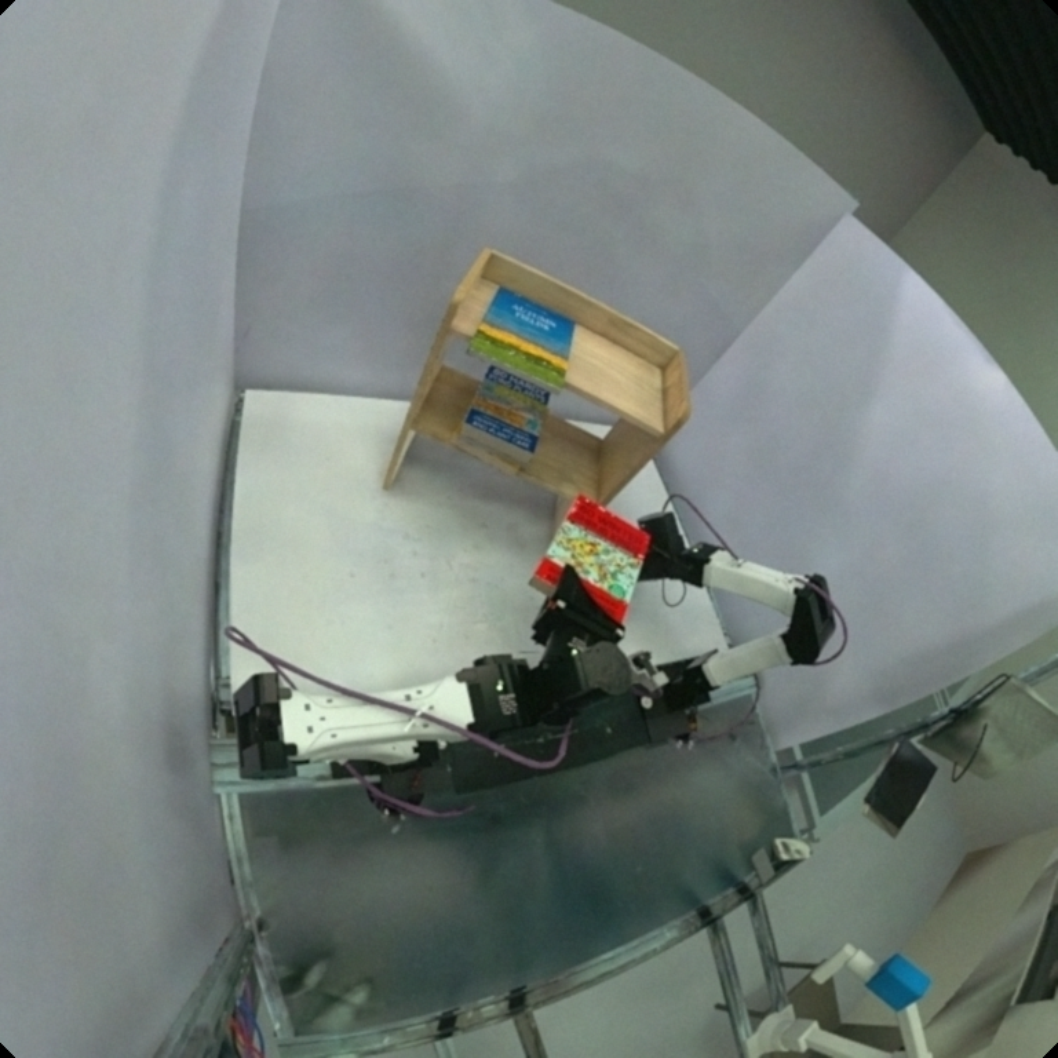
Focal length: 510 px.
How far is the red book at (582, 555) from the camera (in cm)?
71.3
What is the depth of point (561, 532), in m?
0.709
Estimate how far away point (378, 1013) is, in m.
0.500
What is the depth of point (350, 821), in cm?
66.8
